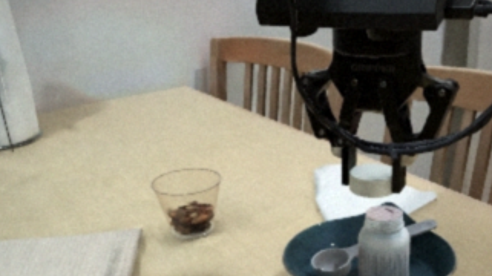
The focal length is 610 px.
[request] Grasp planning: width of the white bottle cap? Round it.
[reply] The span of the white bottle cap from edge to edge is 0.04 m.
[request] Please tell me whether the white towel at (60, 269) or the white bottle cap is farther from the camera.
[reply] As for the white towel at (60, 269) and the white bottle cap, the farther away is the white towel.
